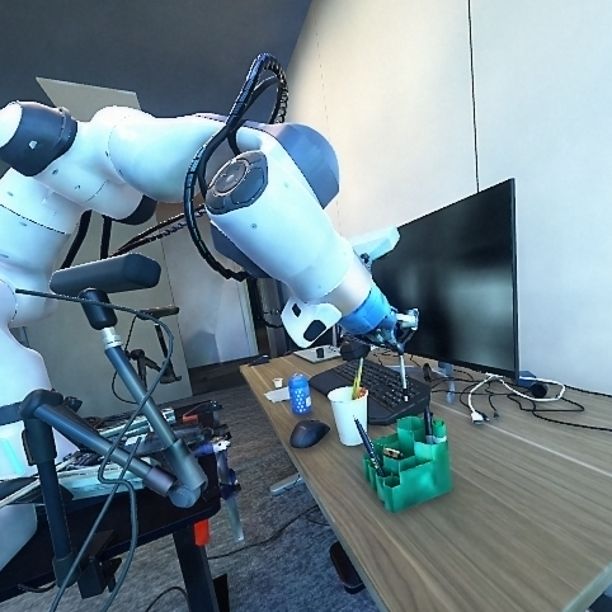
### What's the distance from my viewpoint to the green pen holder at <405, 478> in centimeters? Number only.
38

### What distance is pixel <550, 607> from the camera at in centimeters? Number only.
22

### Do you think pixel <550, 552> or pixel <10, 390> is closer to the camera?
pixel <550, 552>

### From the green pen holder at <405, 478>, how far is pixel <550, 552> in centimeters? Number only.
18

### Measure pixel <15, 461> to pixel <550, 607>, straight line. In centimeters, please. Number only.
85

